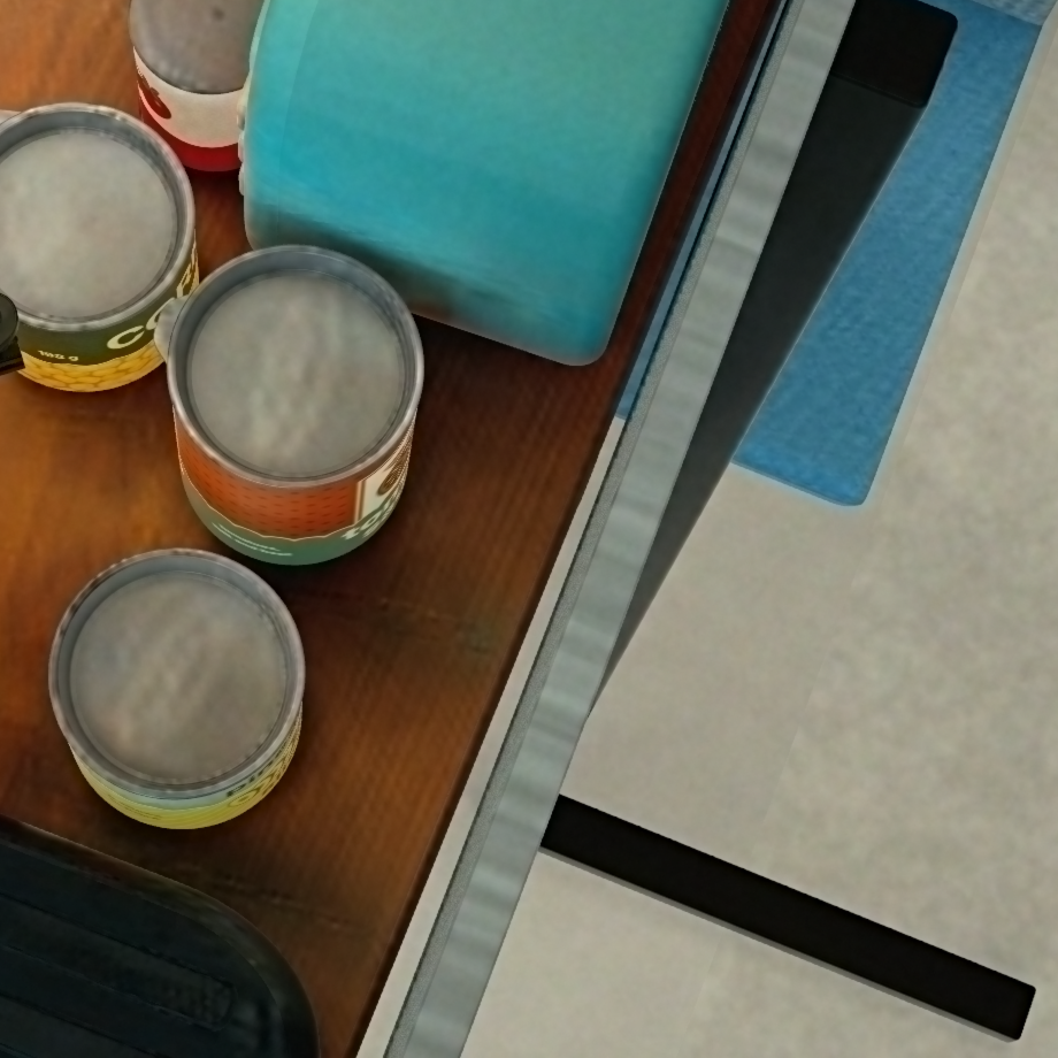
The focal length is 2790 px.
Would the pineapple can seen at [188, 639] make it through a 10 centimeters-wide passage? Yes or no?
yes

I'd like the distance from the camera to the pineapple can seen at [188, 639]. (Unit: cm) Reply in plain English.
Relative to the camera, the pineapple can seen at [188, 639] sits at a depth of 73.2 centimeters.

